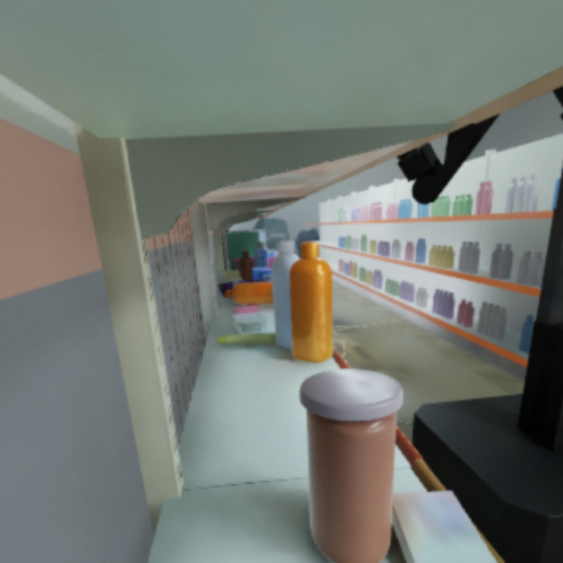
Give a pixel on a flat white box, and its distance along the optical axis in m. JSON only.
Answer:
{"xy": [442, 554], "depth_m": 0.274}

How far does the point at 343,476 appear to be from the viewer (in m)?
0.270

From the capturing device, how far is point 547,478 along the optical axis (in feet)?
3.102

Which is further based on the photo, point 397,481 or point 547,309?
point 547,309

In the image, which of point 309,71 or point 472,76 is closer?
point 309,71

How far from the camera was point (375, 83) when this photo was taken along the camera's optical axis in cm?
25.9

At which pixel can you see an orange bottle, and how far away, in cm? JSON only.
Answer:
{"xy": [306, 302], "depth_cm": 77.4}

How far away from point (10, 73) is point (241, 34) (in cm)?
11.2

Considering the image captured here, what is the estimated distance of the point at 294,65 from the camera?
22.2 centimetres

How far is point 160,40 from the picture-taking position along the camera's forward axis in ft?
0.603

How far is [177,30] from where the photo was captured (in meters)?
0.177

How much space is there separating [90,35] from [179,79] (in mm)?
59

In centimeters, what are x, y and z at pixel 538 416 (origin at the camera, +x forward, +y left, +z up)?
(115.0, -77.4, -42.5)

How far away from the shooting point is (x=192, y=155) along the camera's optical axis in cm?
36.0

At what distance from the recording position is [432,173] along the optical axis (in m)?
1.408

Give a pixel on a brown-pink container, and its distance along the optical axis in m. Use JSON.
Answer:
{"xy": [334, 400], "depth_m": 0.277}

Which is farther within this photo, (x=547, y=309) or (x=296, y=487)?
(x=547, y=309)

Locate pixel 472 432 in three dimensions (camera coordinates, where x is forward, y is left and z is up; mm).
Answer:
(1187, -601, -493)

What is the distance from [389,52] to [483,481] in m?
1.071

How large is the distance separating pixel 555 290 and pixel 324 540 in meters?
1.093
